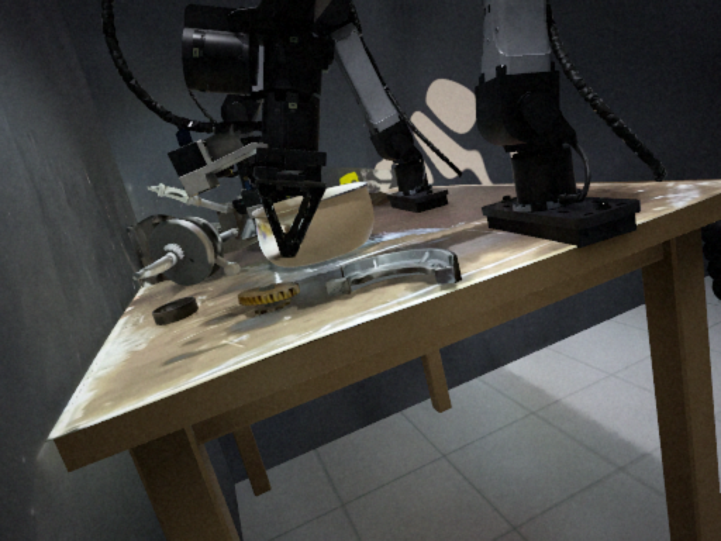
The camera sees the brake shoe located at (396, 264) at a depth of 19 inches.
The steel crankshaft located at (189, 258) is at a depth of 28 inches.
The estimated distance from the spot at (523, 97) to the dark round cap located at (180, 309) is 17 inches.
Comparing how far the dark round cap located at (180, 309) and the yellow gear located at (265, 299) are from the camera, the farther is the dark round cap.
